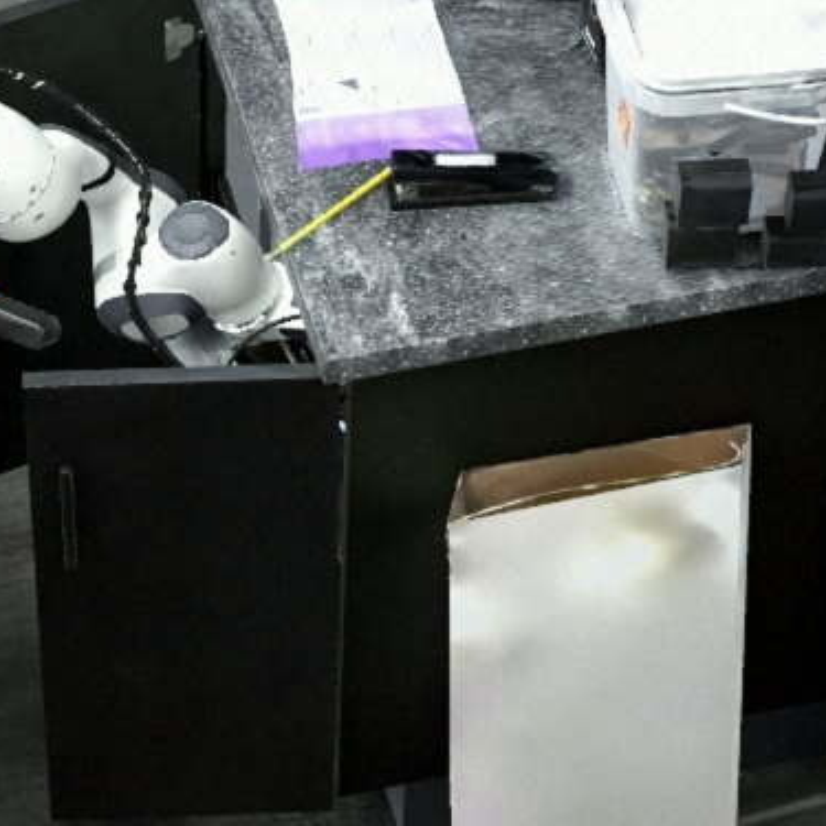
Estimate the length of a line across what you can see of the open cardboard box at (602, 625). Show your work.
Real size ≈ 32.0 cm
Edge pixels: (449, 625), (743, 625)
Size in the image = 743 - 449 = 294 px
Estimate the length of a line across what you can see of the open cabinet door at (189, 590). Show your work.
Real size ≈ 30.7 cm
Edge pixels: (37, 596), (336, 586)
Size in the image = √((336 - 37)² + (596 - 586)²) = 299 px
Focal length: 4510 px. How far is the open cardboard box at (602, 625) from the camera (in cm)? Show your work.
Distance from the camera = focal length · real size / size in the image = 4510 · 32.0 / 294 = 490.9 cm
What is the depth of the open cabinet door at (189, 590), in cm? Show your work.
Distance from the camera = focal length · real size / size in the image = 4510 · 30.7 / 299 = 463.1 cm
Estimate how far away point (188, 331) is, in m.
4.673
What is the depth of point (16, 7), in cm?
473.8
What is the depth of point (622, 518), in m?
4.551
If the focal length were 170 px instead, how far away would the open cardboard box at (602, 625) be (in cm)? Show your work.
Distance from the camera = focal length · real size / size in the image = 170 · 32.0 / 294 = 18.5 cm
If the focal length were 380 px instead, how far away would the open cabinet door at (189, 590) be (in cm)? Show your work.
Distance from the camera = focal length · real size / size in the image = 380 · 30.7 / 299 = 39.0 cm
